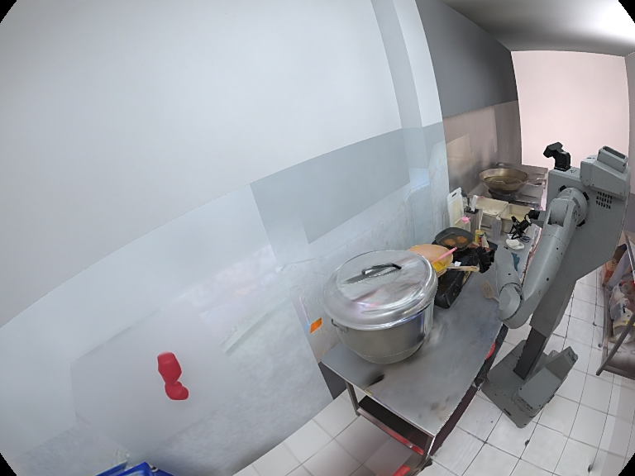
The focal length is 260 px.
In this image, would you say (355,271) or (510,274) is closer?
(510,274)

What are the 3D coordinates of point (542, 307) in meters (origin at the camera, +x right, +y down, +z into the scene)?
(1.180, 0.362, 0.997)

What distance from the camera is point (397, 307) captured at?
0.913 m

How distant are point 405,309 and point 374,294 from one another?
0.458 feet

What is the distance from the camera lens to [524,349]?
1195mm

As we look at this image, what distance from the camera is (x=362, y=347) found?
1.031 m

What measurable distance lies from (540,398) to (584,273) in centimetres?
84.6

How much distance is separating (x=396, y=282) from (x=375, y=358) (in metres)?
0.379

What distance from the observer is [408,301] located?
926 millimetres

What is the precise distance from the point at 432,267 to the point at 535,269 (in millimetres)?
454

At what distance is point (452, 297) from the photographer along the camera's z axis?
1324 millimetres

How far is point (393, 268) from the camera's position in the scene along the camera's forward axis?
1.107 m

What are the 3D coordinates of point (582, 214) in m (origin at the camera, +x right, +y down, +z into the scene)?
(1.035, -0.092, 0.658)

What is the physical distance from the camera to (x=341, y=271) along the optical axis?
119.9cm

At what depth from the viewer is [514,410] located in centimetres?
110.7

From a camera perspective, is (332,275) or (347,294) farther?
(332,275)

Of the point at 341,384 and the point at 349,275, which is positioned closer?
the point at 349,275
